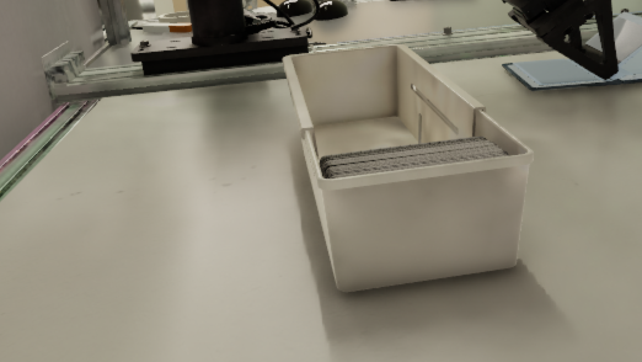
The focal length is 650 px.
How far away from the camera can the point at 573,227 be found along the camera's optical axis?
0.343 m

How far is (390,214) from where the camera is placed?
0.288 meters

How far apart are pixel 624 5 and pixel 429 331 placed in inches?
33.55

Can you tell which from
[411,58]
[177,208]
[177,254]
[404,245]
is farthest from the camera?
[411,58]

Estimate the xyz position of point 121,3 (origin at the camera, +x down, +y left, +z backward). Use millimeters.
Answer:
(-265, 297, -972)

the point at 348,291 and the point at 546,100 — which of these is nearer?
the point at 348,291

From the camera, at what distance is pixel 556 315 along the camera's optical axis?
10.75 inches

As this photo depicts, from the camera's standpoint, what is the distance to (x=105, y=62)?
0.877m

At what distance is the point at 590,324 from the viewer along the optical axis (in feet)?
0.871

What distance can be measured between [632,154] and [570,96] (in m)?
0.147

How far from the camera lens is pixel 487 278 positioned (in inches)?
12.00

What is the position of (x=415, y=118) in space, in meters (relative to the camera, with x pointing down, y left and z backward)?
(-0.046, -0.070, -0.481)

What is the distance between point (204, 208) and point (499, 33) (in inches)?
20.34

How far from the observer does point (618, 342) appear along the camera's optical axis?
9.96 inches

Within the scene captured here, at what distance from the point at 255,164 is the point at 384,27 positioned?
20.93 inches

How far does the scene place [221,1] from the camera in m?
0.724

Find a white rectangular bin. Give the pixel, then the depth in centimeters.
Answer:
[443, 228], 29.4 centimeters

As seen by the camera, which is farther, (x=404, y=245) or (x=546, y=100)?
(x=546, y=100)
